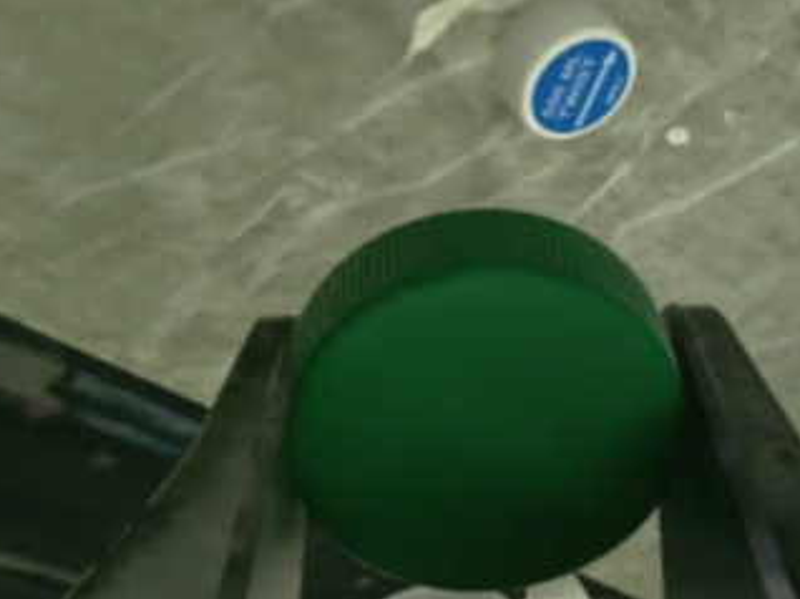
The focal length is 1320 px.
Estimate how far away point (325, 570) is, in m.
0.412
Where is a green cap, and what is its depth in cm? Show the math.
Position in the image: (469, 424)
Edge pixels: (291, 400), (683, 400)
Span in the image = 683 - 291 = 392 px
Real span ≈ 3.7 cm
Depth = focal length · real span / span in the image = 1320 · 3.7 / 392 = 12.5 cm
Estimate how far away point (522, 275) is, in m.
0.119
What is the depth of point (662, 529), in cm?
14.0
